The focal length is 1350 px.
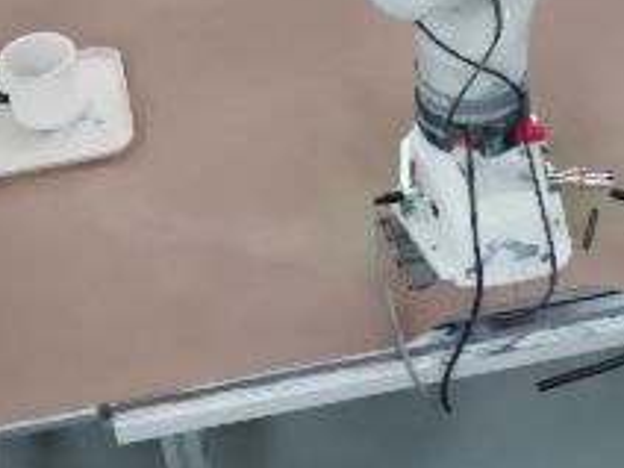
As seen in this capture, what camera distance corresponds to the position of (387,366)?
4.545 ft

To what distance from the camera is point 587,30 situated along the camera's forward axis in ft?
5.758

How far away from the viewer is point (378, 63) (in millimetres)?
1736

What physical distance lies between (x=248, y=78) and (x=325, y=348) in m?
0.475

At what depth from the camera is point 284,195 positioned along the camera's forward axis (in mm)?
1565

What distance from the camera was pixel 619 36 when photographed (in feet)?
5.712

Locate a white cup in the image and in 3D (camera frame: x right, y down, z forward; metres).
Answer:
(25, 69), at (-0.364, -0.209, 1.695)

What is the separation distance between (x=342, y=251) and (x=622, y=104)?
0.413 metres

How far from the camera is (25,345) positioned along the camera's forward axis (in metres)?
1.422

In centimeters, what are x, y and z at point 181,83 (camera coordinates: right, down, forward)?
(-16.9, -19.4, 173.3)

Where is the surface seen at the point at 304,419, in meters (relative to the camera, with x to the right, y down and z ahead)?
(-0.013, 0.309, 2.273)

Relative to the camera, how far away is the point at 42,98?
1633 mm

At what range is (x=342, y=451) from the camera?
2.220 meters
